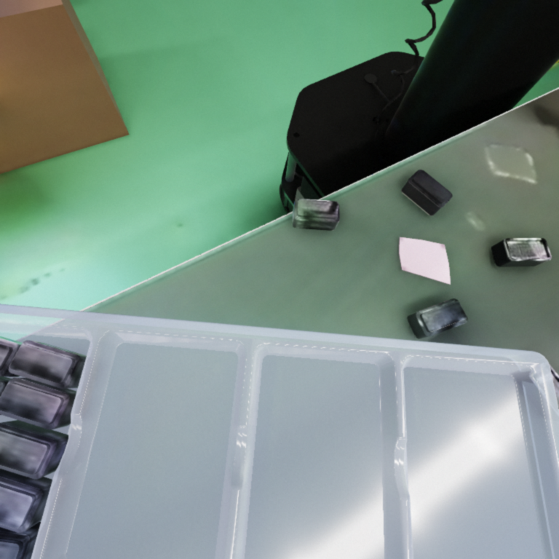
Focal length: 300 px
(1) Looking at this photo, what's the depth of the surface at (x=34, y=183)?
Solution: 38.6 in.
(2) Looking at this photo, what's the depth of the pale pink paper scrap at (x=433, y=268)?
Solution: 7.2 in.
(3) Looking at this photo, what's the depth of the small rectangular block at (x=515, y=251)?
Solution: 7.1 in.
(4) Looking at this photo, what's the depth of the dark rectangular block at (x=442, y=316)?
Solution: 6.4 in.
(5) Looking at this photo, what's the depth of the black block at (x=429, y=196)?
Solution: 7.4 in.
